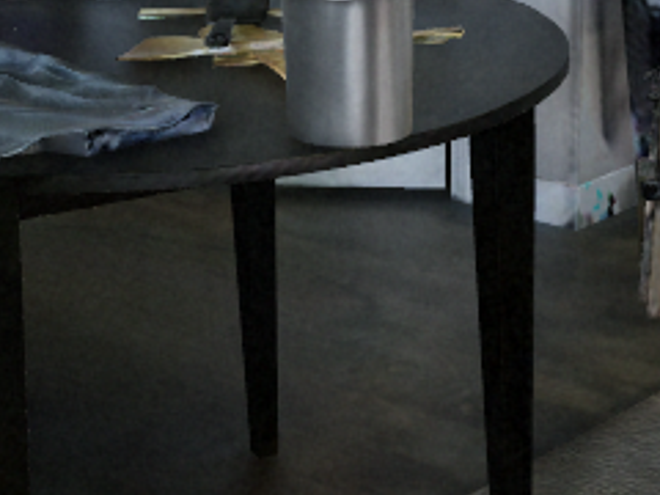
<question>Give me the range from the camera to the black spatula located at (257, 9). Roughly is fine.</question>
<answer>That's 2.7 m.</answer>
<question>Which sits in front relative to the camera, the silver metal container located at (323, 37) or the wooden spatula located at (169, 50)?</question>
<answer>The silver metal container is closest.</answer>
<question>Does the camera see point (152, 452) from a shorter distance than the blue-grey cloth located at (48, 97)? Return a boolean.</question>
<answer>False</answer>
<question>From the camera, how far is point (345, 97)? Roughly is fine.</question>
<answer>2.2 m, roughly.</answer>
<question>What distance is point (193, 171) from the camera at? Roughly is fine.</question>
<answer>2.1 m.</answer>
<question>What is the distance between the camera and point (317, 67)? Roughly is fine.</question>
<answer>2.2 m, roughly.</answer>
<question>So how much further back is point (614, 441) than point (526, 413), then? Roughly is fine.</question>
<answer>By about 0.7 m.</answer>
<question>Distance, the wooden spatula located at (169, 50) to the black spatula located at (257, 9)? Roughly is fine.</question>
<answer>~0.2 m</answer>
